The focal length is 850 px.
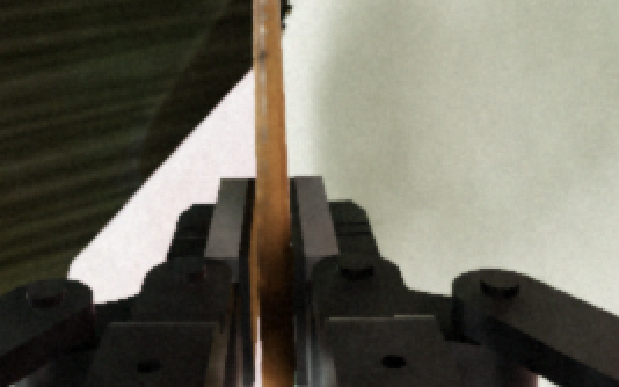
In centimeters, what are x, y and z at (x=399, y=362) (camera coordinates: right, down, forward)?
(0.9, 1.7, 8.8)

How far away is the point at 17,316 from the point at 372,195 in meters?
0.17

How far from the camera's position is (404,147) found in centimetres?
24.6

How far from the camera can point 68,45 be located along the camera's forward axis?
3.898 feet

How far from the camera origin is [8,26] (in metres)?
1.14

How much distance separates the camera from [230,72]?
4.382 ft

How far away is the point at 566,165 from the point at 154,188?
52.6cm

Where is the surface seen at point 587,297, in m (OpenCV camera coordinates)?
(0.066, 0.025, 0.209)

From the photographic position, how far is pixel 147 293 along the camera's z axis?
111mm

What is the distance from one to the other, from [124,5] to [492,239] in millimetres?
1106

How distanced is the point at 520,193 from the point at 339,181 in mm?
73

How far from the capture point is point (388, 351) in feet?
0.29

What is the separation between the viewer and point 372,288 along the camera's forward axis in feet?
0.37

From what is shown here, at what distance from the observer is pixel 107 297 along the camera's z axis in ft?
2.77
